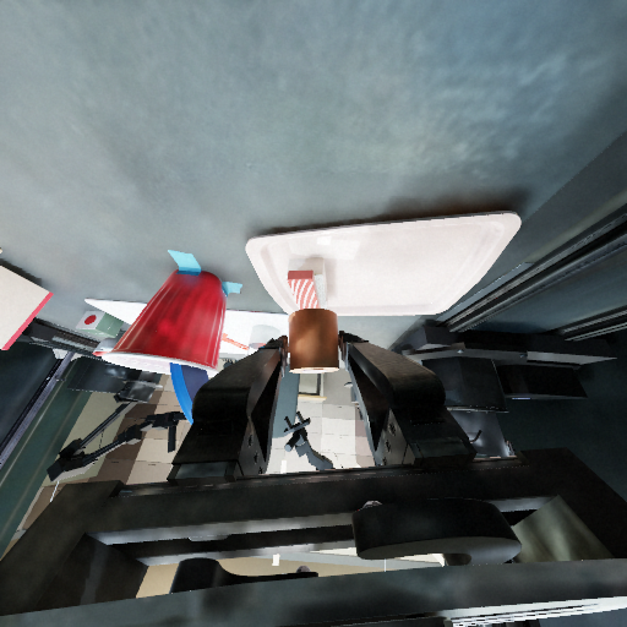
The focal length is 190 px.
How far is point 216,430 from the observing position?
6.4 cm

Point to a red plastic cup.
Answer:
[179,321]

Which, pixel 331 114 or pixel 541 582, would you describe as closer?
pixel 541 582

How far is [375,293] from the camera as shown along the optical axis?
23.8cm

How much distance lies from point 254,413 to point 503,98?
0.647ft

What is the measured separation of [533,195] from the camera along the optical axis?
0.421ft

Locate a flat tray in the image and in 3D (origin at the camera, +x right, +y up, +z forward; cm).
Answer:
(371, 285), at (6.8, 3.2, 22.5)

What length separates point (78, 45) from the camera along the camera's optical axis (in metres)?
0.086

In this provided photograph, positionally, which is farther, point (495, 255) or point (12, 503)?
point (12, 503)

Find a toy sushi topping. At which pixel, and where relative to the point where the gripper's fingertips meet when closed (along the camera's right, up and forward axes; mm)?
(304,287), offset (-9, 43, 34)

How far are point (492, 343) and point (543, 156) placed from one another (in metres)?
0.251

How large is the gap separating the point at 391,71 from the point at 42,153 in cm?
21.9

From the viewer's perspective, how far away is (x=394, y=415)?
6.8 centimetres

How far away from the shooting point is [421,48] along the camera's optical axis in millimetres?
81

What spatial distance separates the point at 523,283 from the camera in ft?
0.621

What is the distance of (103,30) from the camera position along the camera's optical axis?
0.082 metres

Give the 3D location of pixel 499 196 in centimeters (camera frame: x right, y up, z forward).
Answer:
(12.6, 8.0, 13.1)

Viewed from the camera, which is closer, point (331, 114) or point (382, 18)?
point (382, 18)

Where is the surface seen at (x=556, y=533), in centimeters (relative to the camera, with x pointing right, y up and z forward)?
(6.4, -5.8, 5.1)

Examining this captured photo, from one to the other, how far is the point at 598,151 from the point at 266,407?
0.230 metres
